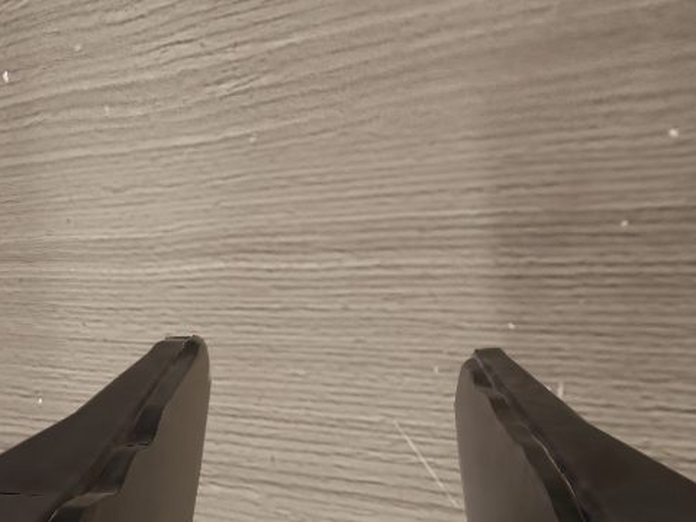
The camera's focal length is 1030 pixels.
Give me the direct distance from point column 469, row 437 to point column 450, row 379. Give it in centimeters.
around 11.2 cm

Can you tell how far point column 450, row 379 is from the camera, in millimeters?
around 248 mm

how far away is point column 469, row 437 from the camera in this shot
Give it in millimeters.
around 137 mm

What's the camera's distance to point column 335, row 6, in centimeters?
around 25.6 cm

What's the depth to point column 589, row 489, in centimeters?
around 9.0 cm

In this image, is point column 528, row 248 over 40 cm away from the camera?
nope

